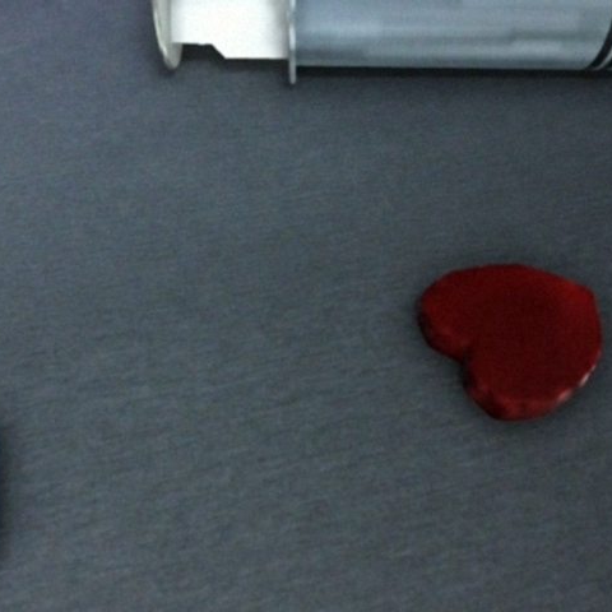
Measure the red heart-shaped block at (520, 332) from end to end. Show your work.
Physical span ≈ 5.9 cm
Endpoints: (469, 267), (571, 396)
Apparent span = √((571 − 469)² + (396 − 267)²) = 164 px
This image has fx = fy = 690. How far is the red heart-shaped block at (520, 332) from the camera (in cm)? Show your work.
Distance from the camera = focal length × physical span / apparent span = 690 × 5.9 / 164 = 24.8 cm
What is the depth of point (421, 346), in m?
0.26
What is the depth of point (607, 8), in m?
0.31
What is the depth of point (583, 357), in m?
0.24
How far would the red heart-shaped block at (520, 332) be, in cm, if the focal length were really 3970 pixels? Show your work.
Distance from the camera = focal length × physical span / apparent span = 3970 × 5.9 / 164 = 142.8 cm
